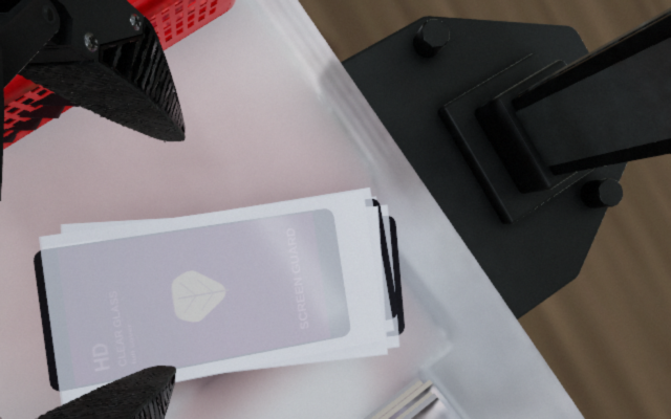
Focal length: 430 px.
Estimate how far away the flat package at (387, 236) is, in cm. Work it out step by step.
Actual size ≈ 4.5 cm
Opposite edges: (383, 205), (394, 276)
Size in the image = √((394 - 383)² + (276 - 205)²) = 72 px
Distance = focal length · actual size / size in the image = 430 · 4.5 / 72 = 26.9 cm
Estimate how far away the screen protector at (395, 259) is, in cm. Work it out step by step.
Actual size ≈ 7.1 cm
Opposite edges: (392, 217), (402, 332)
Size in the image = √((402 - 392)² + (332 - 217)²) = 115 px
Distance = focal length · actual size / size in the image = 430 · 7.1 / 115 = 26.5 cm
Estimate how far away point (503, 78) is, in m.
0.782
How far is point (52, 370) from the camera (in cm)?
22.1
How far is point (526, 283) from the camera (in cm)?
80.2
